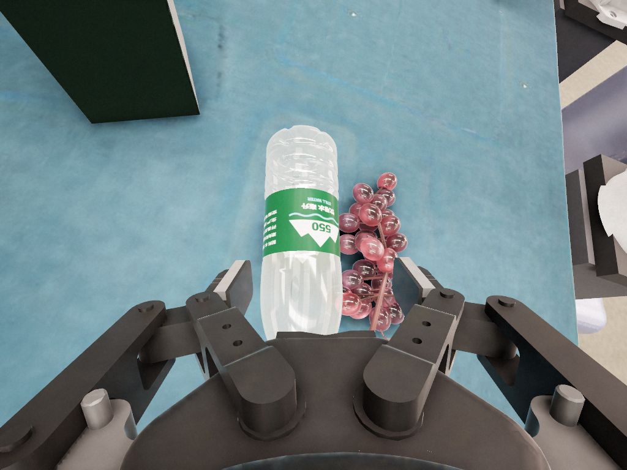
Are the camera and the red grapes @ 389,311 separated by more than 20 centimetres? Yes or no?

yes

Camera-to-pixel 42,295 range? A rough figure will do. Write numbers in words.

twenty-one centimetres

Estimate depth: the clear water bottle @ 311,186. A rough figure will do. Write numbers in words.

twenty-two centimetres

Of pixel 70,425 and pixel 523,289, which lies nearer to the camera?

pixel 70,425

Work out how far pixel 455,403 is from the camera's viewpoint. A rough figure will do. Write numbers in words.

six centimetres

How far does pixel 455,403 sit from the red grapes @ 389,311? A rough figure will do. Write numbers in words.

nineteen centimetres

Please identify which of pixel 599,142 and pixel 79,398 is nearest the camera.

pixel 79,398

